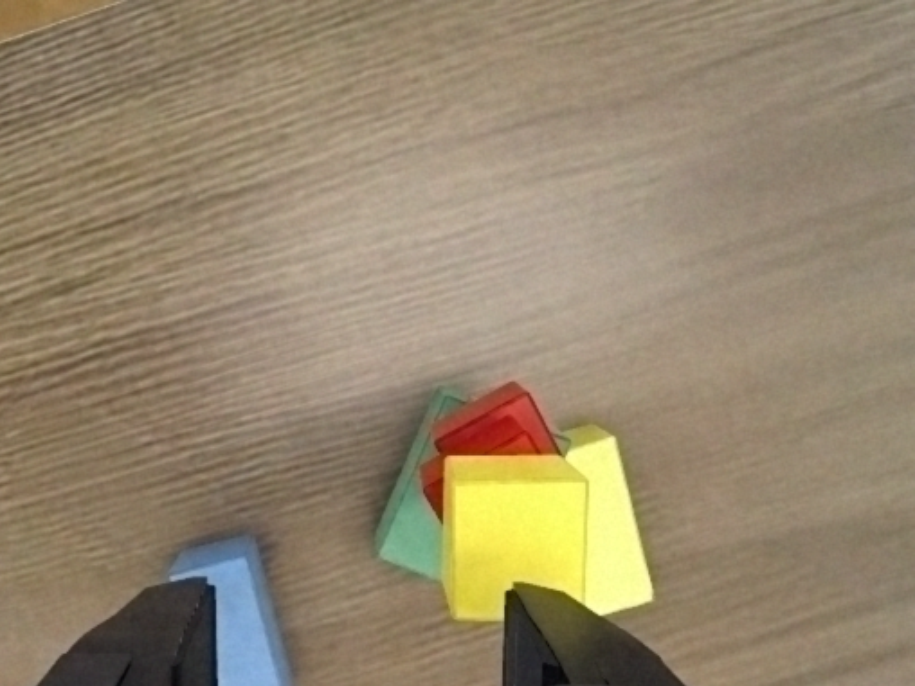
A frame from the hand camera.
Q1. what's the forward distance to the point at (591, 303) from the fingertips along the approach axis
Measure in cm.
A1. About 17cm.

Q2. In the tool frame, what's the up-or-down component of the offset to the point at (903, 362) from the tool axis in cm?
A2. Up 4cm.

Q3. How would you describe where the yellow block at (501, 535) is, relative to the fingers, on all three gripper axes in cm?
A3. Right 3cm, then up 1cm, then forward 2cm.

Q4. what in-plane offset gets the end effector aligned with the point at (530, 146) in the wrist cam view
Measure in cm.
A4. Right 6cm, then up 11cm.

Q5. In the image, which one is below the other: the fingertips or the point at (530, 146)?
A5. The fingertips.

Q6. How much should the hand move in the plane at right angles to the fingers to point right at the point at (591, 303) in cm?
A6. Right 9cm, then up 6cm.

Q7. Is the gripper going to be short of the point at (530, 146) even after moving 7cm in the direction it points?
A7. Yes.

